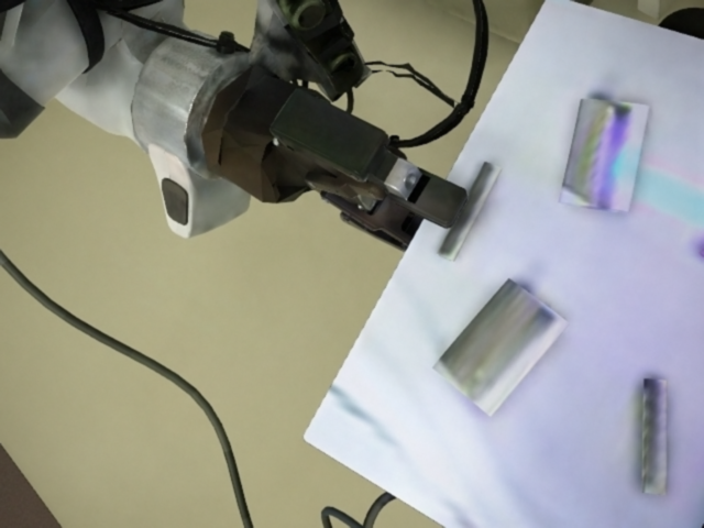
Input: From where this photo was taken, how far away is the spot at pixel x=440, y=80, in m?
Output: 1.36 meters from the camera.
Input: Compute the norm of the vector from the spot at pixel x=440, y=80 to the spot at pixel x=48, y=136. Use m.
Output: Around 0.80 meters, point to point.
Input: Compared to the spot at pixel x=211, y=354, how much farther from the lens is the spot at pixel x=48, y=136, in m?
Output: Roughly 0.26 meters.
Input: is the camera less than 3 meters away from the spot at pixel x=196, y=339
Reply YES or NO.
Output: YES
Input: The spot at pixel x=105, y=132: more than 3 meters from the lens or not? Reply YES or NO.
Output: NO
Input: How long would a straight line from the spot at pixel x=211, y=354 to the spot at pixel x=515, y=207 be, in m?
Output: 0.97 meters or so.
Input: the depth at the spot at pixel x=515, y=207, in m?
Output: The spot at pixel x=515, y=207 sits about 0.44 meters away.
